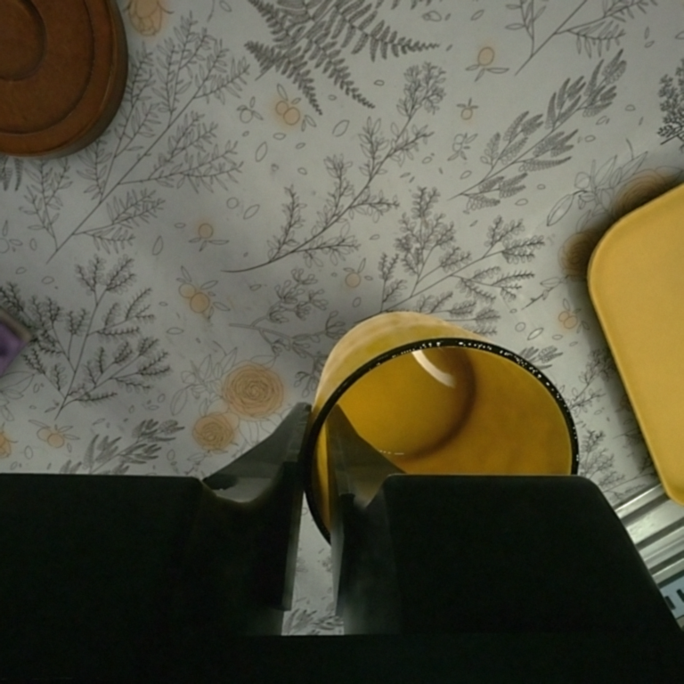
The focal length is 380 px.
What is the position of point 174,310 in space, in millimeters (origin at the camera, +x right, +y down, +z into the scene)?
(-103, -19, 230)

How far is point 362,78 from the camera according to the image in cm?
19.9

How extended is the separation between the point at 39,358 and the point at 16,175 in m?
0.106

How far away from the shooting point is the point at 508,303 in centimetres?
23.6

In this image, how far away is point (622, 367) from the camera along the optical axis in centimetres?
23.2

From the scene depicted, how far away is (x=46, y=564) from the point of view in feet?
0.087

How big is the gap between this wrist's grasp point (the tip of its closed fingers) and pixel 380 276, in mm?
112

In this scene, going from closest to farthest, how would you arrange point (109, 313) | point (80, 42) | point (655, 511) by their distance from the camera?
point (80, 42) < point (109, 313) < point (655, 511)

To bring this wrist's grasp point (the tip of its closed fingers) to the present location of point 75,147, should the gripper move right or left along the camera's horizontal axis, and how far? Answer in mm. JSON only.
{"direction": "left", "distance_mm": 131}

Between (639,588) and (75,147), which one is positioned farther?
(75,147)

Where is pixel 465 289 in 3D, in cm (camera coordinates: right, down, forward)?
(7.6, -3.2, 23.3)

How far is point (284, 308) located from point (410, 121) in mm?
126

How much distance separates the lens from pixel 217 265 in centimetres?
22.4

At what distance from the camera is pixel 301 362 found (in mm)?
242

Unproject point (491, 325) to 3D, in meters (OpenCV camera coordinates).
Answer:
(0.095, -0.010, 0.239)

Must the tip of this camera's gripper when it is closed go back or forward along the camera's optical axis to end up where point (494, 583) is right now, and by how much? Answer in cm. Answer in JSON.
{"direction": "back", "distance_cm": 11.3}

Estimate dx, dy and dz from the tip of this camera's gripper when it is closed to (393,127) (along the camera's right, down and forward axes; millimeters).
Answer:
(37, -139, 66)

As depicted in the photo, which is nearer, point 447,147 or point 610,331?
point 447,147

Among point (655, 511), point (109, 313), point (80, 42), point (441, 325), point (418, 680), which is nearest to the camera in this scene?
point (418, 680)

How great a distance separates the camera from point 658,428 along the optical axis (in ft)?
0.847

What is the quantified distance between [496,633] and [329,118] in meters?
0.228

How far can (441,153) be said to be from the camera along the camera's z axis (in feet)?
0.691

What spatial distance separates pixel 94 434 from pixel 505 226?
0.293 metres

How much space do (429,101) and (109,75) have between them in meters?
0.162

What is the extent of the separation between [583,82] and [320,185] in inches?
5.99

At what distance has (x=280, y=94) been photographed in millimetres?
200

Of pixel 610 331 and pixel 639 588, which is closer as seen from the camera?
pixel 639 588
